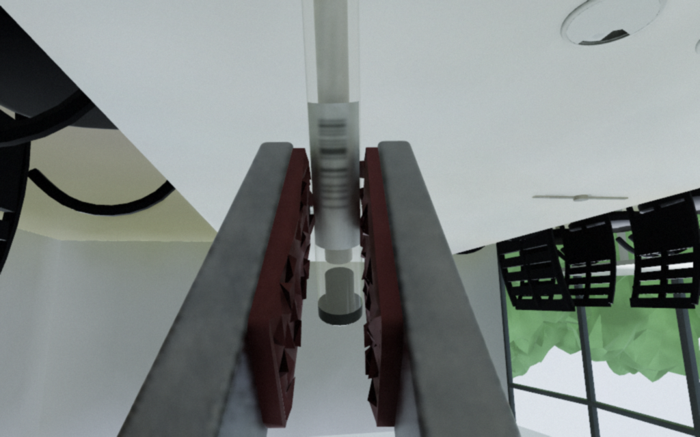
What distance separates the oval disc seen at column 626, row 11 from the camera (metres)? 0.303 metres.
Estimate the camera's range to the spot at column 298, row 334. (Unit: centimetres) 5.4 centimetres.
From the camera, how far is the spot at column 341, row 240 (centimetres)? 7.7 centimetres.
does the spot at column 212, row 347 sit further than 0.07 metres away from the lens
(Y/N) N.
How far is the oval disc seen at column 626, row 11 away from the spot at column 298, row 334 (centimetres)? 36.1 centimetres.
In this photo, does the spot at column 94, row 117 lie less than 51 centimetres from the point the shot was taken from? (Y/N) N.
